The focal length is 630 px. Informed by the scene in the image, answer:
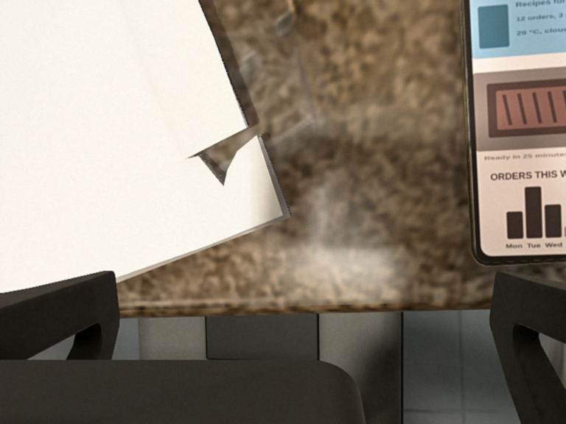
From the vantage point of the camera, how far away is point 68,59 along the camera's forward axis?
0.40m

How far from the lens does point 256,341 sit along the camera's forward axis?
3.577 feet

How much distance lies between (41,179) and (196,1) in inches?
6.00

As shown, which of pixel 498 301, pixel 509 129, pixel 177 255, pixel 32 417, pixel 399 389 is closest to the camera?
pixel 32 417

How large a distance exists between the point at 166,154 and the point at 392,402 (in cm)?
82.1

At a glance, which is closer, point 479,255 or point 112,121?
point 479,255

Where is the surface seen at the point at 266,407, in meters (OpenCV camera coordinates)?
(-0.002, 0.020, 0.063)

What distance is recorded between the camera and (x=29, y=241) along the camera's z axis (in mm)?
410

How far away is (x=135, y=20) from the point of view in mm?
383

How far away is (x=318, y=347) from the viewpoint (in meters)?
1.08

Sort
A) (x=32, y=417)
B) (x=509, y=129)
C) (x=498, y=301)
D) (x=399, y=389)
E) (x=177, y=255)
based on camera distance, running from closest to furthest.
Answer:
(x=32, y=417), (x=498, y=301), (x=509, y=129), (x=177, y=255), (x=399, y=389)

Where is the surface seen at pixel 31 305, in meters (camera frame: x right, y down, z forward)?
(-0.041, 0.015, 0.103)

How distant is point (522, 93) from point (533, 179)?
4.9 centimetres

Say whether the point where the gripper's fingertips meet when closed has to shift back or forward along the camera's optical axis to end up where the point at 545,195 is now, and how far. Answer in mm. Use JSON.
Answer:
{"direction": "forward", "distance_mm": 209}

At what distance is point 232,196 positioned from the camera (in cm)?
37.4

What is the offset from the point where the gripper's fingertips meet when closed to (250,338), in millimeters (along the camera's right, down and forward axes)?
(-62, 199, 940)

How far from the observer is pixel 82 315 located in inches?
4.96

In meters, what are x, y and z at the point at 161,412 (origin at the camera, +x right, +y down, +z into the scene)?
(-0.012, 0.020, 0.064)

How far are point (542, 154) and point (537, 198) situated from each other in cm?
2.5

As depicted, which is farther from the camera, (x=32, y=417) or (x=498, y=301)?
(x=498, y=301)

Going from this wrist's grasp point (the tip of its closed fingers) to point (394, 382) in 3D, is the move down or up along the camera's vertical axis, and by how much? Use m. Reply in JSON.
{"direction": "down", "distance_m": 0.271}

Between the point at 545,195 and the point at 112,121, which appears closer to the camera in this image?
the point at 545,195

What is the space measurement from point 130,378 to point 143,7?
0.35 m

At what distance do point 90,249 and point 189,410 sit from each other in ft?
1.16

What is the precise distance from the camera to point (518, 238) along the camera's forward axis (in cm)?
36.5

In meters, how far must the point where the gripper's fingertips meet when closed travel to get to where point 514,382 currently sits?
0.05

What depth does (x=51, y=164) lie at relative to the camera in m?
0.40
